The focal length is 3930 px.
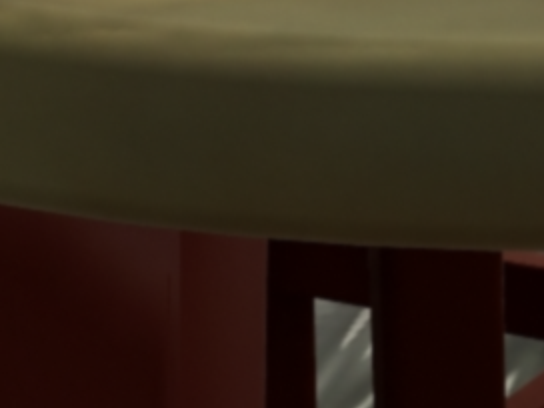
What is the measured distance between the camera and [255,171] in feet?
1.462

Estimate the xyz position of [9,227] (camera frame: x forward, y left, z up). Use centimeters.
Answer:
(50.0, 3.3, -0.3)

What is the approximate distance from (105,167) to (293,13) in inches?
1.10

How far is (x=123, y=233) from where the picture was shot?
0.489m

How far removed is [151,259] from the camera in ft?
1.598

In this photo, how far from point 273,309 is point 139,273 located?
3.505 ft

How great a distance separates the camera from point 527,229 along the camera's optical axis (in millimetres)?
441

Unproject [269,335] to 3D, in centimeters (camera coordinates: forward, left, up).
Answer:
(155.9, 0.1, -5.2)

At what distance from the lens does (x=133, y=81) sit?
44.8cm

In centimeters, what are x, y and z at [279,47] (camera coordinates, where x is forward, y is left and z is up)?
(44.2, -0.1, 1.8)

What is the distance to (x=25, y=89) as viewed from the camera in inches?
17.90

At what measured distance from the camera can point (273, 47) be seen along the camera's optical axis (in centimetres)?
44.2

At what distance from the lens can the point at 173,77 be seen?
0.445 m

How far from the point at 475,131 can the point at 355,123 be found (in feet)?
0.045

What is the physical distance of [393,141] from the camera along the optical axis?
440 millimetres
